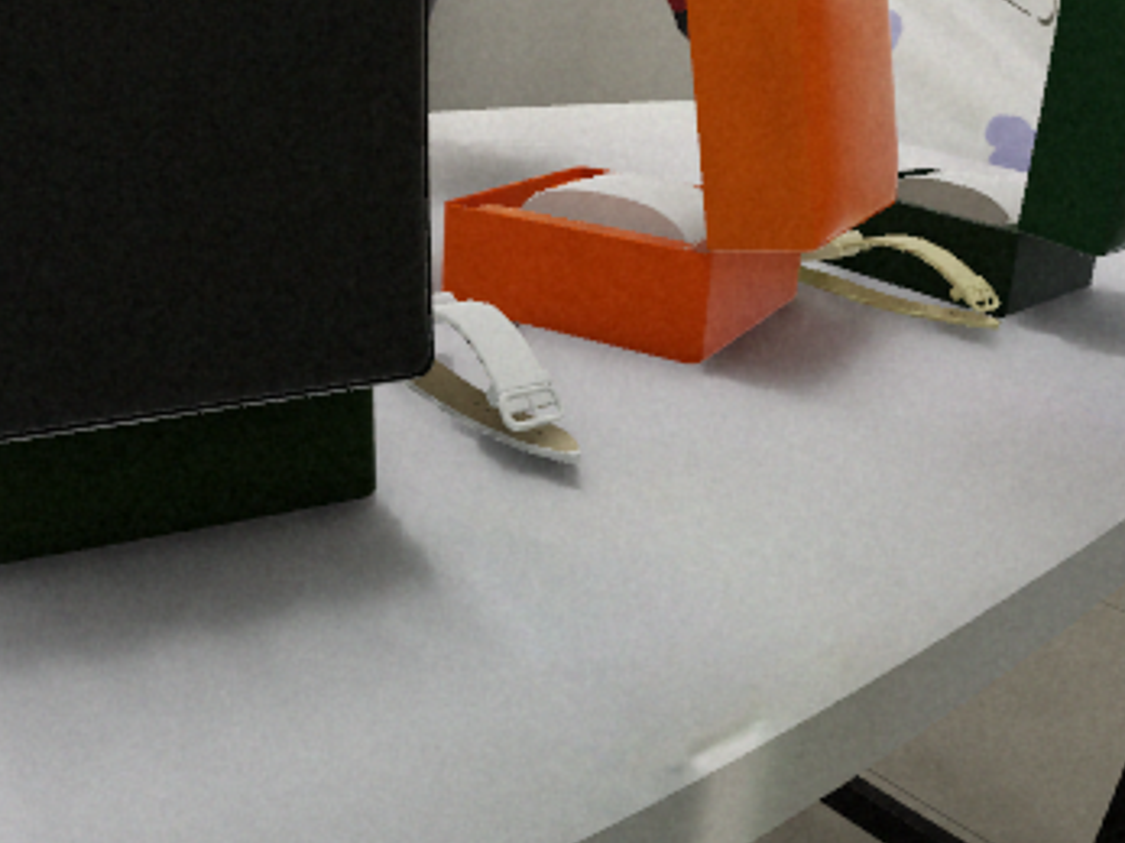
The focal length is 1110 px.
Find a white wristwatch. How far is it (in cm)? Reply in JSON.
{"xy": [507, 403], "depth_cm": 27.3}
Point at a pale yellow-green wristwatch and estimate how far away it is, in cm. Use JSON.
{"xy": [860, 293], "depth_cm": 44.5}
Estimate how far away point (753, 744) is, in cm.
18.3
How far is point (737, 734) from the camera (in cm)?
18.6
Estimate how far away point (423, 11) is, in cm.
19.6
